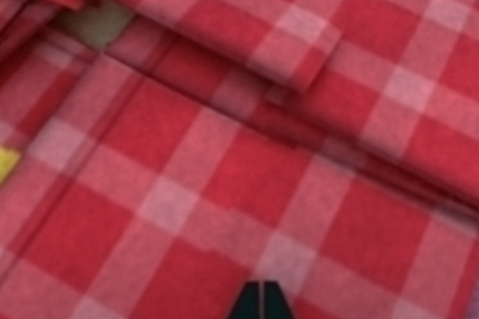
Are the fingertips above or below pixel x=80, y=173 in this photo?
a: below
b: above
a: below

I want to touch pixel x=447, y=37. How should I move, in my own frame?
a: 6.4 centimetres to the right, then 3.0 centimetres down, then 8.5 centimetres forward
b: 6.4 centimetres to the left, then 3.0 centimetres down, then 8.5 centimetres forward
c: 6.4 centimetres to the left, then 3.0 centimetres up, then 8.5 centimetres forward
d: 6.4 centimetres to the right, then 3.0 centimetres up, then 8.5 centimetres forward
d: 6.4 centimetres to the right, then 3.0 centimetres up, then 8.5 centimetres forward

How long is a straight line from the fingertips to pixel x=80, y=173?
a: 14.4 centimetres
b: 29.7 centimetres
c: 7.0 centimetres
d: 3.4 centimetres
c: 7.0 centimetres

